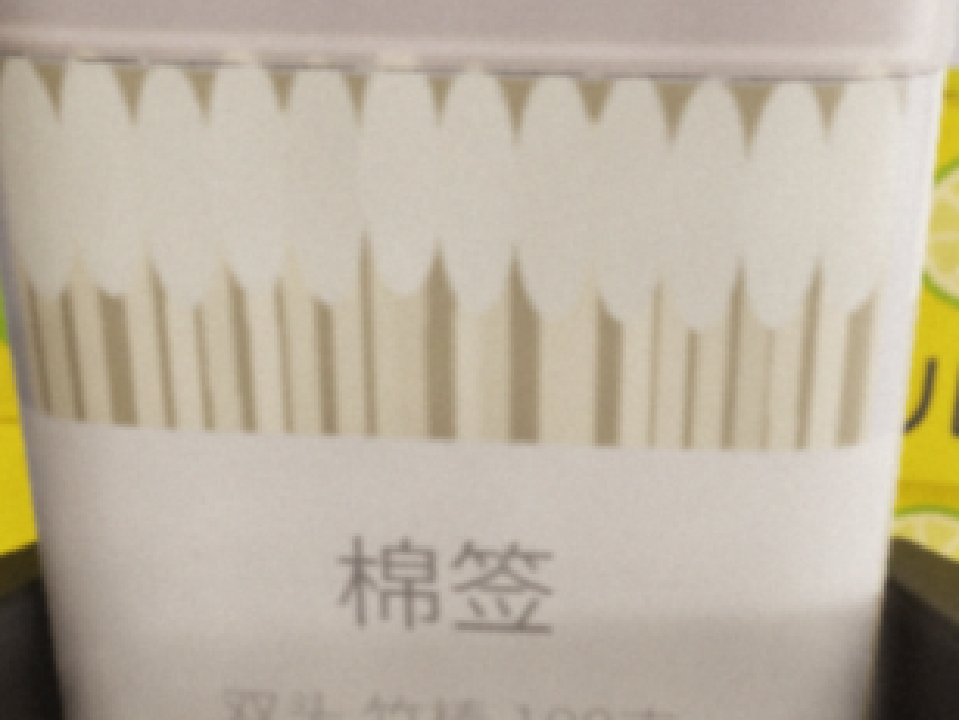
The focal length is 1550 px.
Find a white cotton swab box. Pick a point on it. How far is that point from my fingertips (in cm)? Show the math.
Where the fingertips would meet: at (458, 607), depth: about 12.0 cm
White cotton swab box: at (481, 550), depth: about 9.6 cm
Ahead = object depth - fingertip depth = 9.6 - 12.0 = -2.4 cm
Right of the fingertips: about 0.3 cm
Down from the fingertips: about -0.6 cm
Straight-line distance = sqrt(ahead^2 + right^2 + down^2) = sqrt((-2.4)^2 + 0.3^2 + (-0.6)^2) = 2.5 cm
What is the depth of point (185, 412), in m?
0.093
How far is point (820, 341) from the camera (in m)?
0.090
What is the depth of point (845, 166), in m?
0.085
